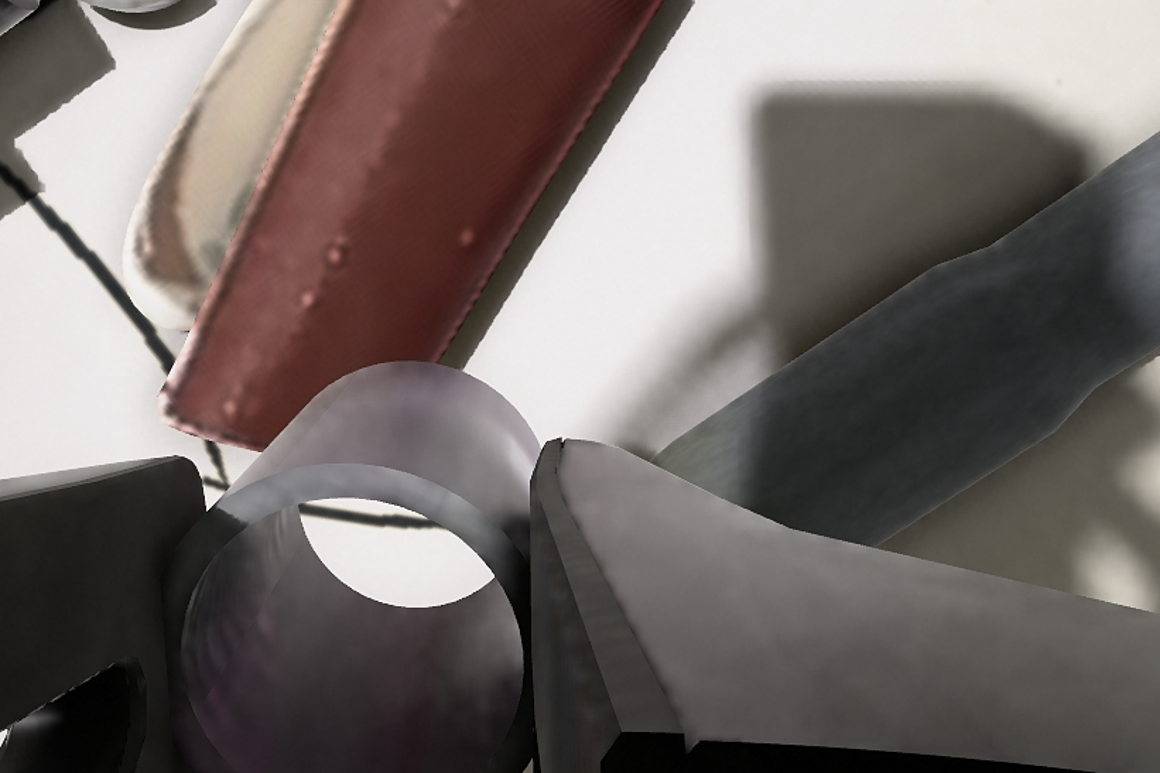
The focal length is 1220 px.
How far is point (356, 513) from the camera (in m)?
0.170
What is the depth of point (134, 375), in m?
0.164
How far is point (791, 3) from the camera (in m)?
0.155
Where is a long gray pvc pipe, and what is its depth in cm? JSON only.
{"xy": [924, 373], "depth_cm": 14.4}
